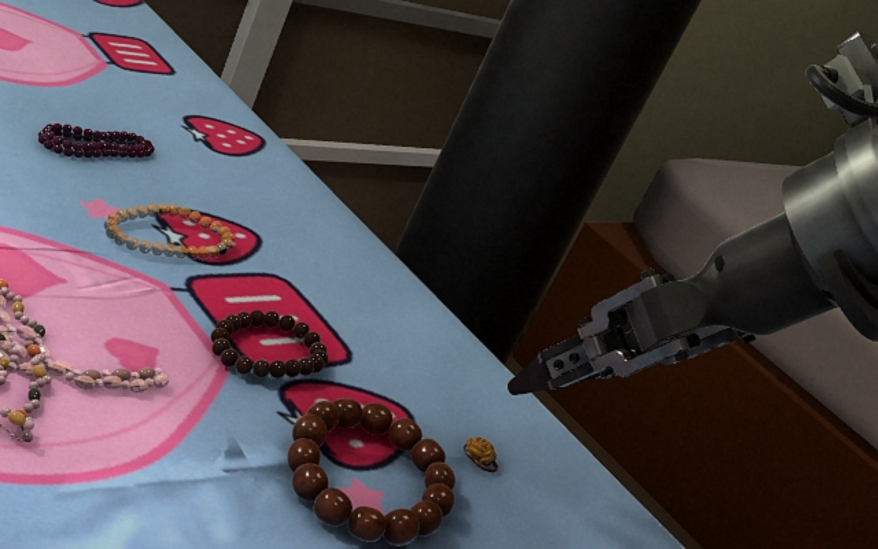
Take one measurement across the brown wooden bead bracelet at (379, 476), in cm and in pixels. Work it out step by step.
Physical size ≈ 8.9 cm
Edges: (292, 433), (449, 511)
Size in the image = √((449 − 292)² + (511 − 433)²) = 175 px
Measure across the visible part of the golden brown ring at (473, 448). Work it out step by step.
Physical size ≈ 2.4 cm
Edges: (467, 439), (497, 469)
Size in the image = √((497 − 467)² + (469 − 439)²) = 42 px
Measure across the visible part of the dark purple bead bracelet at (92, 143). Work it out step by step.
Physical size ≈ 7.9 cm
Edges: (38, 135), (153, 152)
Size in the image = √((153 − 38)² + (152 − 135)²) = 116 px
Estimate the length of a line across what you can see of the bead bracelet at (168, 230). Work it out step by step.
Physical size ≈ 8.0 cm
Edges: (105, 220), (234, 241)
Size in the image = √((234 − 105)² + (241 − 220)²) = 131 px
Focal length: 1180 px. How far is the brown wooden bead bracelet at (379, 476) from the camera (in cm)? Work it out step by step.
Distance = focal length × physical size ÷ size in the image = 1180 × 8.9 ÷ 175 = 60.0 cm
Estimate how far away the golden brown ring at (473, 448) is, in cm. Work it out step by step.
Distance = focal length × physical size ÷ size in the image = 1180 × 2.4 ÷ 42 = 67.4 cm
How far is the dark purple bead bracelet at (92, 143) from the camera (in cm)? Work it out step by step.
Distance = focal length × physical size ÷ size in the image = 1180 × 7.9 ÷ 116 = 80.4 cm
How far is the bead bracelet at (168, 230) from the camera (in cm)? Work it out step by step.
Distance = focal length × physical size ÷ size in the image = 1180 × 8.0 ÷ 131 = 72.1 cm
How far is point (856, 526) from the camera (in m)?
1.82
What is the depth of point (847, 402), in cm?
183.4
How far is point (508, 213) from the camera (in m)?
0.91
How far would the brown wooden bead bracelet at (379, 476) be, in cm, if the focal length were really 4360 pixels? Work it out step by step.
Distance = focal length × physical size ÷ size in the image = 4360 × 8.9 ÷ 175 = 221.7 cm
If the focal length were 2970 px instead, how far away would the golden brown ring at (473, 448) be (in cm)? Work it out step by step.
Distance = focal length × physical size ÷ size in the image = 2970 × 2.4 ÷ 42 = 169.7 cm
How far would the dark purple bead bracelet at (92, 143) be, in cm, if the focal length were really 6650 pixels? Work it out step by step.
Distance = focal length × physical size ÷ size in the image = 6650 × 7.9 ÷ 116 = 452.9 cm
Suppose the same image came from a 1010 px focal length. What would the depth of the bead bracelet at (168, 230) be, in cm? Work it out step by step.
Distance = focal length × physical size ÷ size in the image = 1010 × 8.0 ÷ 131 = 61.7 cm
